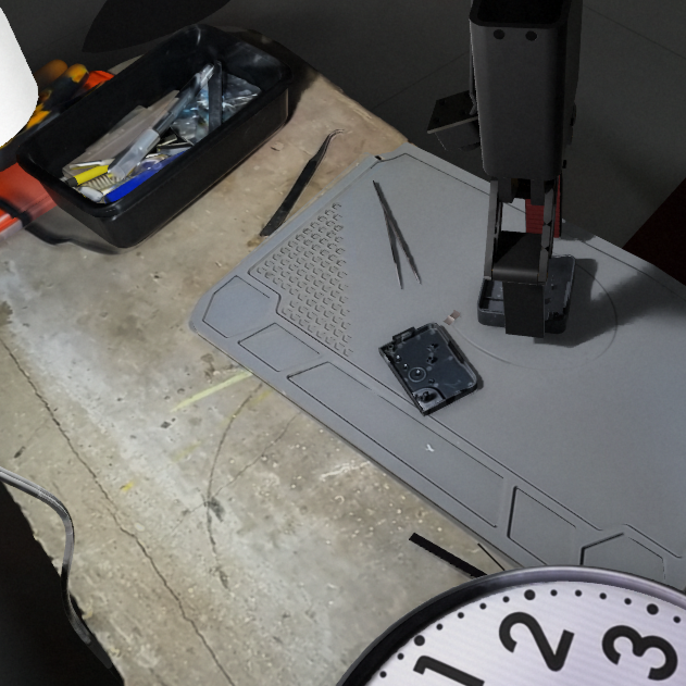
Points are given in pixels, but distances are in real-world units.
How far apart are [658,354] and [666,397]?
3.1 cm

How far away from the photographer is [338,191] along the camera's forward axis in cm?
74.5

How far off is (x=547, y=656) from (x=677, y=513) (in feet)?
0.382

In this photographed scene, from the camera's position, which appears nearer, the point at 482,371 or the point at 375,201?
the point at 482,371

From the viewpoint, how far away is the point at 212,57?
830 mm

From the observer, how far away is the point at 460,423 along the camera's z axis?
60.9 centimetres

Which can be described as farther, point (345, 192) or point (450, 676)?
point (345, 192)

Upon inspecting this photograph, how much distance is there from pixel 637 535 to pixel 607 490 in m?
0.031

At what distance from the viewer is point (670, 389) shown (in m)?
0.601

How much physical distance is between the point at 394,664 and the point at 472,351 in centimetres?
20.8

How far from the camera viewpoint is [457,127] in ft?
1.772

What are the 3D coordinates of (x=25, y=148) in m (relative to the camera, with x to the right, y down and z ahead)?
(-0.231, -0.142, 0.744)

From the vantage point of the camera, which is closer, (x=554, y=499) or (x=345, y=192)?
(x=554, y=499)

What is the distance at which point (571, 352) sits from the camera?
0.628 meters

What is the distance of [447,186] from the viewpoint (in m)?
0.734

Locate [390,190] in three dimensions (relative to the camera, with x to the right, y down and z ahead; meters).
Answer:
(0.035, -0.111, 0.740)

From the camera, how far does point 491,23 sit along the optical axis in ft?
1.454
